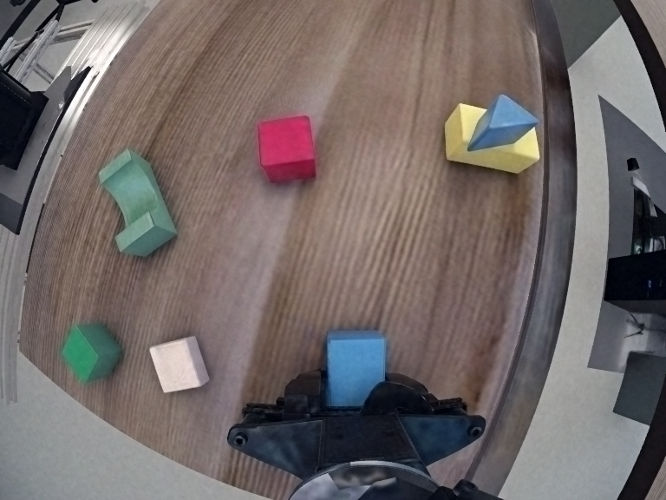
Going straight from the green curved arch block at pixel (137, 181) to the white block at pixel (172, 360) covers 11.8cm.
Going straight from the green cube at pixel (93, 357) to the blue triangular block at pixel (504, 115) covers 27.9cm.
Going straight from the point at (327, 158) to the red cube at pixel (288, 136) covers 3.7cm.
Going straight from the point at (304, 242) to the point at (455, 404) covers 12.2cm.
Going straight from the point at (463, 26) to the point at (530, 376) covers 29.8cm.
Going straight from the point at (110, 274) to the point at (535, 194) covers 31.8cm.
